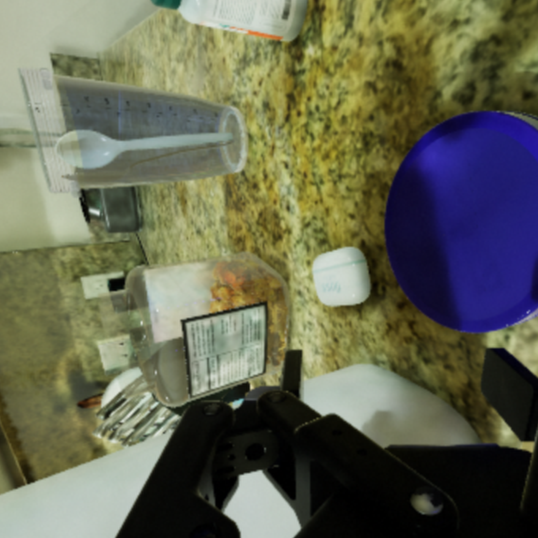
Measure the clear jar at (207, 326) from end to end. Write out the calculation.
Physical span ~ 20.5 cm
Opposite edges: (107, 346), (289, 310)
Span in the image = sqrt((289 - 107)**2 + (346 - 310)**2) = 186 px
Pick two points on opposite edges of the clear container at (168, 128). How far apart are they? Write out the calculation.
Physical span ~ 9.0 cm
Opposite edges: (119, 186), (137, 86)
Span in the image = sqrt((137 - 119)**2 + (186 - 86)**2) = 102 px
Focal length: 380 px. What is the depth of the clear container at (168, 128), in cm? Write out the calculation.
Depth = focal length * physical span / span in the image = 380 * 9.0 / 102 = 33.5 cm
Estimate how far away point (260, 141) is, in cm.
38.9
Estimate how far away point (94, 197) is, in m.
0.871
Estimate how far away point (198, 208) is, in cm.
58.8
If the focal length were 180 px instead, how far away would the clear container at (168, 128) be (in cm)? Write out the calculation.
Depth = focal length * physical span / span in the image = 180 * 9.0 / 102 = 15.9 cm
